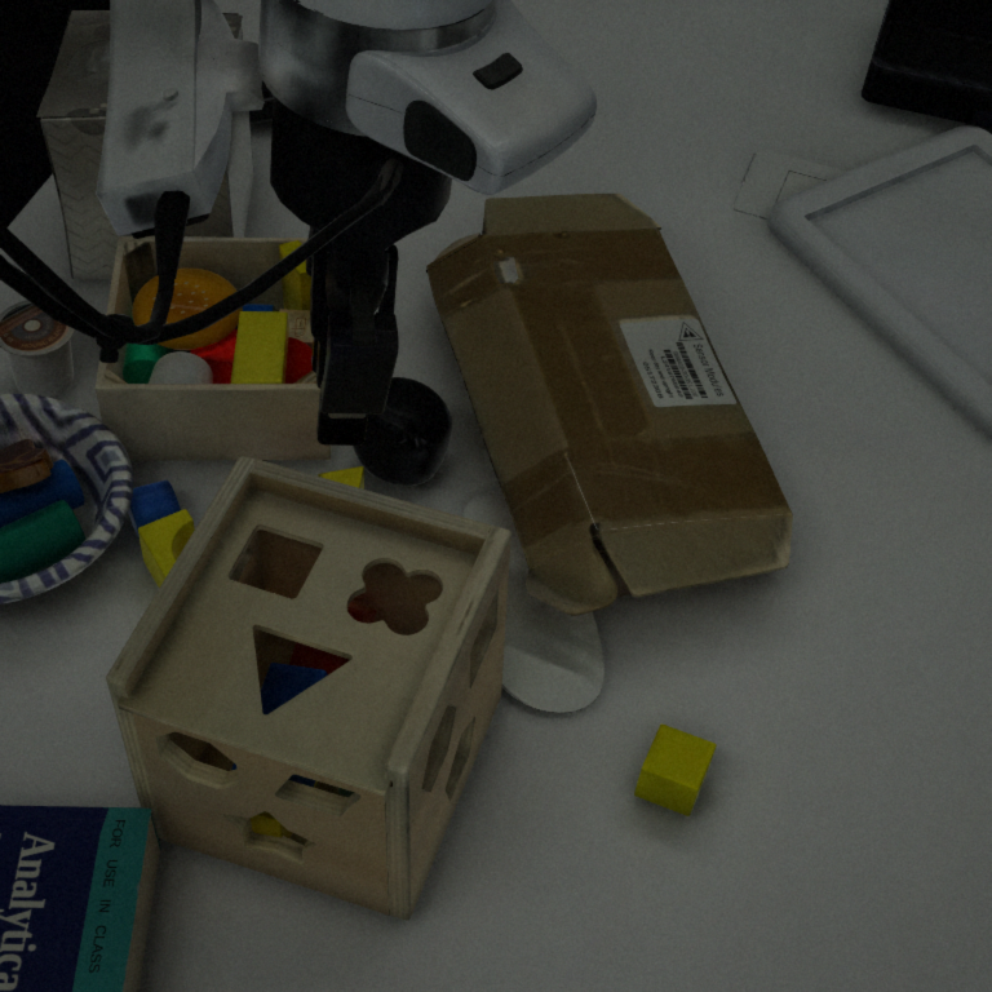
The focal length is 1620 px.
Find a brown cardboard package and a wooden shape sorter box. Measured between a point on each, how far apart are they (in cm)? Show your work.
Brown cardboard package: at (630, 508), depth ≈ 87.8 cm
Wooden shape sorter box: at (270, 532), depth ≈ 81.3 cm
Difference in the image plane ≈ 18.6 cm
Depth difference = 87.8 - 81.3 = 6.5 cm
Straight-line distance = √(difference in the image plane² + depth difference²) = √(18.6² + 6.5²) = 19.7 cm
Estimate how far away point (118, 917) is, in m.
0.74
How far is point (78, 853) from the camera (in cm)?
75.7
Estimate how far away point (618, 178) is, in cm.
115.3
